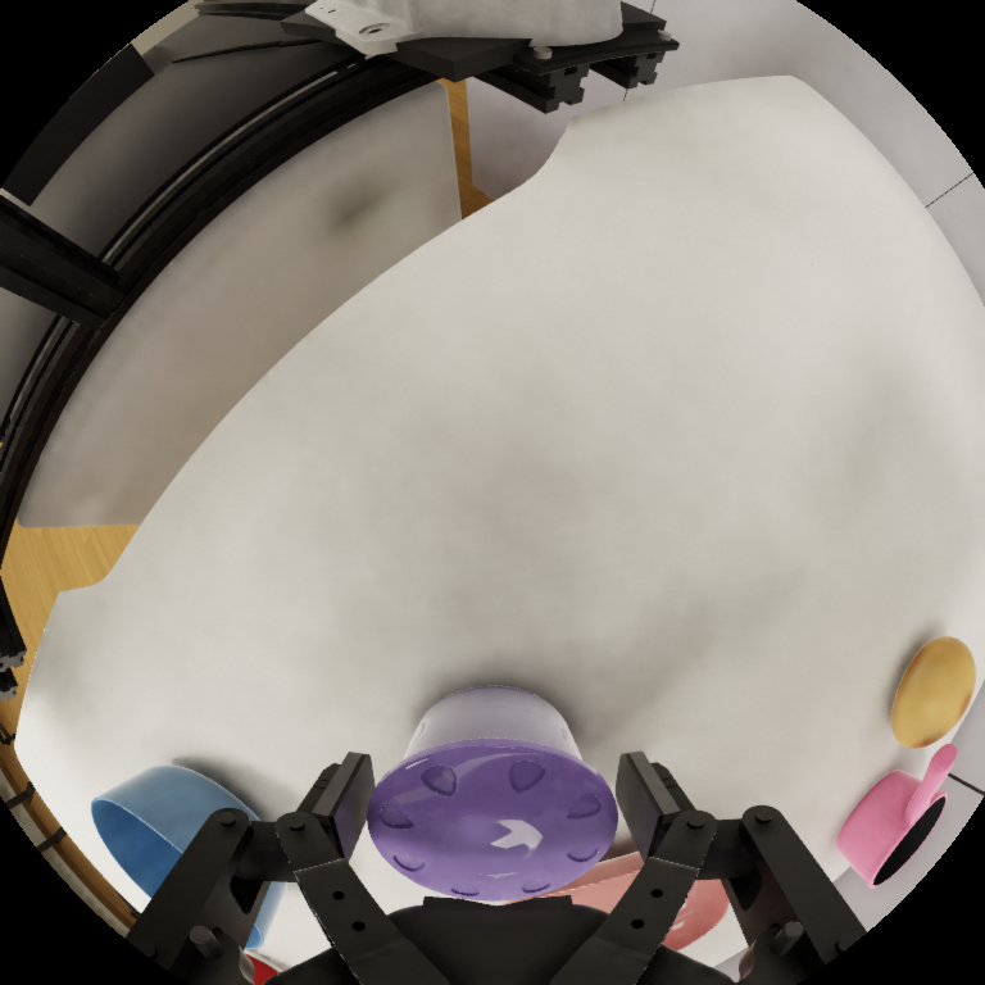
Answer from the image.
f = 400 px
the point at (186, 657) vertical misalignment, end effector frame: Up 20mm.
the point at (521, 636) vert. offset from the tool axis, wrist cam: Up 46mm.
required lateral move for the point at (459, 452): Left.
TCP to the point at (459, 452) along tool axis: 22mm.
